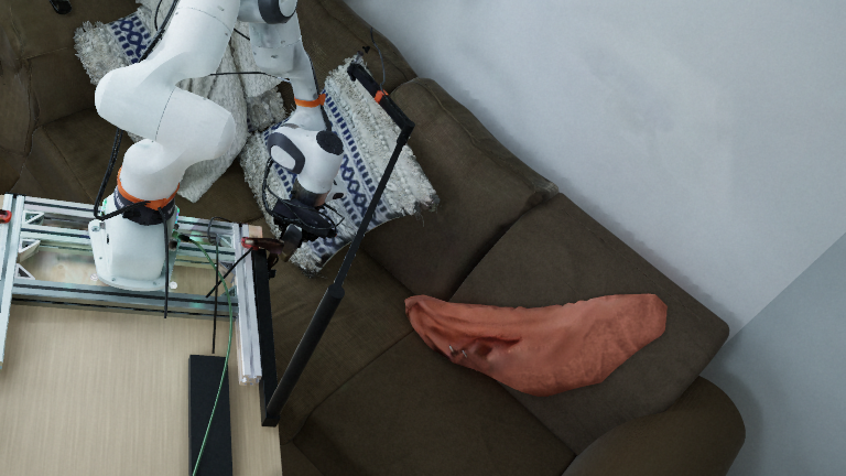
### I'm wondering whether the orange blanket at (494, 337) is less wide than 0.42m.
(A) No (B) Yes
(B)

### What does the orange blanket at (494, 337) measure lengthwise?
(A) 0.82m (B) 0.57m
(B)

